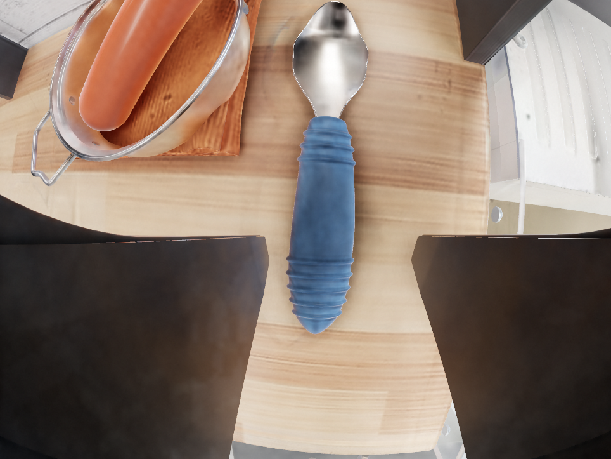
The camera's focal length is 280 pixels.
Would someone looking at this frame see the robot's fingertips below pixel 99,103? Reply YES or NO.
YES
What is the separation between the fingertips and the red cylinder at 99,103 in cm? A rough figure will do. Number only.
11
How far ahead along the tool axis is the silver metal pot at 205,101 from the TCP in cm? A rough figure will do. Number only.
3
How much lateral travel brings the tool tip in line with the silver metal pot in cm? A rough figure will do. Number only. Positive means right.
-5
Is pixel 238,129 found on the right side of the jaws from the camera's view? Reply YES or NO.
NO
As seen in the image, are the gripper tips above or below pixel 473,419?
above
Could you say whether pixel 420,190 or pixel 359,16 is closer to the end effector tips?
pixel 420,190
